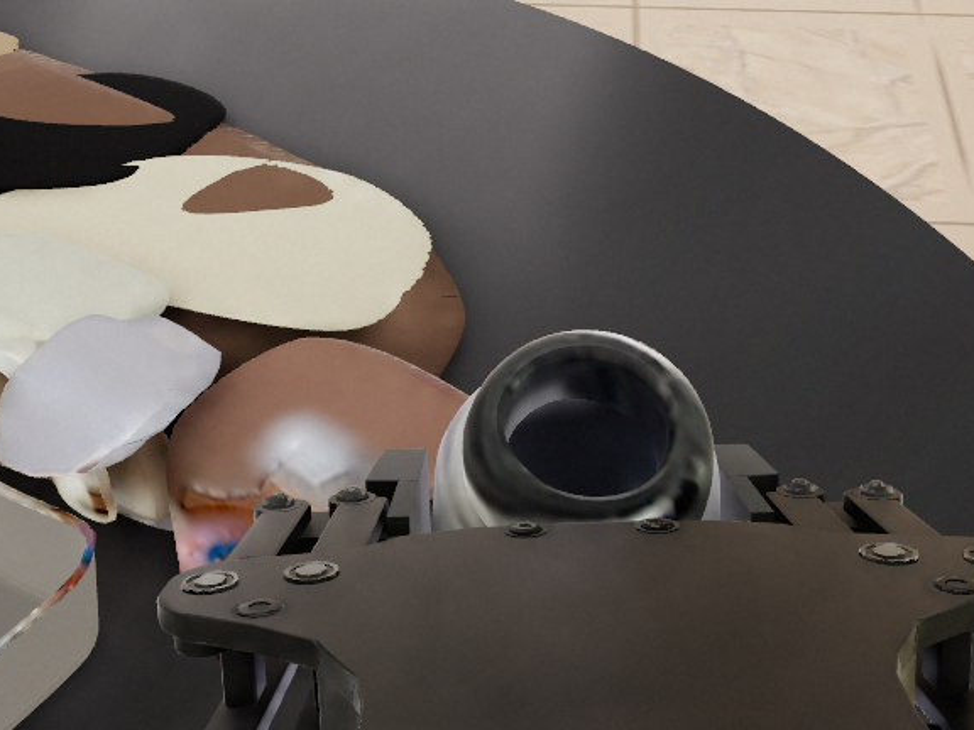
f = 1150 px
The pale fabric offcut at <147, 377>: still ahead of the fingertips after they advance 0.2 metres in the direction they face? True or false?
False.
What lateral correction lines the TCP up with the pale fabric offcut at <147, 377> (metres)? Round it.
0.10 metres to the left, more or less.
